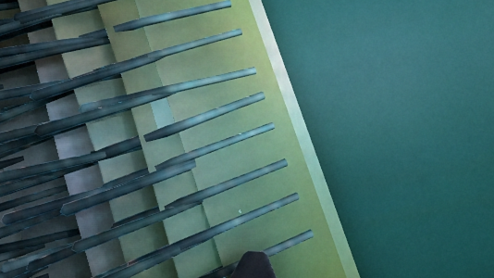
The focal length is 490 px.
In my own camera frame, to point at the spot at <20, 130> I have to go up.
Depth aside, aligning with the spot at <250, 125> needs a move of 0.1 inches to the left and 1.0 inches up.
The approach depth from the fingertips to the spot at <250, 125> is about 0.9 inches.
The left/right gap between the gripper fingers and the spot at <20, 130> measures 1.9 inches to the left.
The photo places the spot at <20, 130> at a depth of 4.0 inches.
